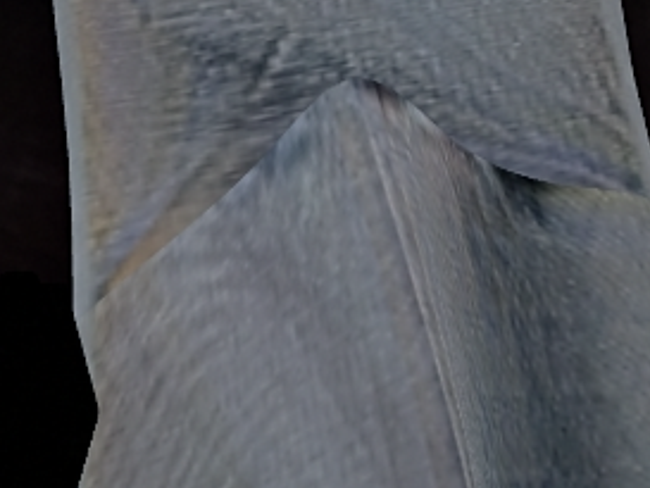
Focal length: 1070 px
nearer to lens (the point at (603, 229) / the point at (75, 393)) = point at (75, 393)
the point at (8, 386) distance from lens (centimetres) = 11.0
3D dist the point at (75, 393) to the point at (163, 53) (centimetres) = 9.1
